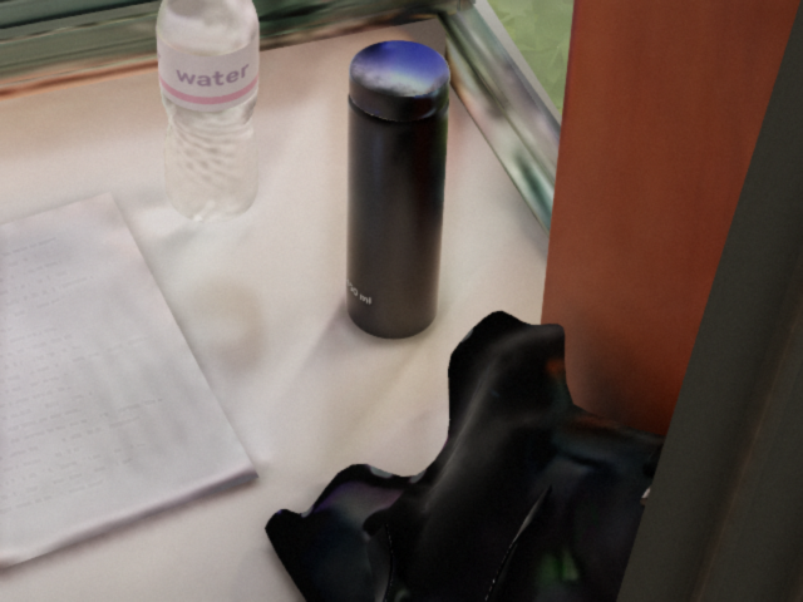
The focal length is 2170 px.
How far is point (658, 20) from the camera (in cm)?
109.7
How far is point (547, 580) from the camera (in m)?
1.16
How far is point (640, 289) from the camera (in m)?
1.20
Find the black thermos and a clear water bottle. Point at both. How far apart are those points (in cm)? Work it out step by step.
Black thermos: pixel (393, 251), depth ≈ 140.9 cm
Clear water bottle: pixel (217, 158), depth ≈ 149.4 cm
Offset across the image ≈ 13.8 cm
Depth offset = 149.4 - 140.9 = 8.5 cm
Total distance = √(offset across the image² + depth offset²) = √(13.8² + 8.5²) = 16.2 cm
